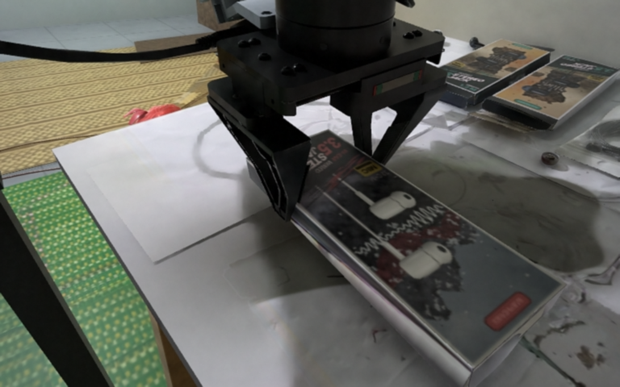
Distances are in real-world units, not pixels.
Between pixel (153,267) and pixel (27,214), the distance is 1.33 m.
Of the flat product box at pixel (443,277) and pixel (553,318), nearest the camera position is the flat product box at pixel (443,277).
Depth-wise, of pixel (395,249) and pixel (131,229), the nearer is pixel (395,249).
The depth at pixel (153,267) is 0.25 m.
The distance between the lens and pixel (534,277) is 0.19 m.
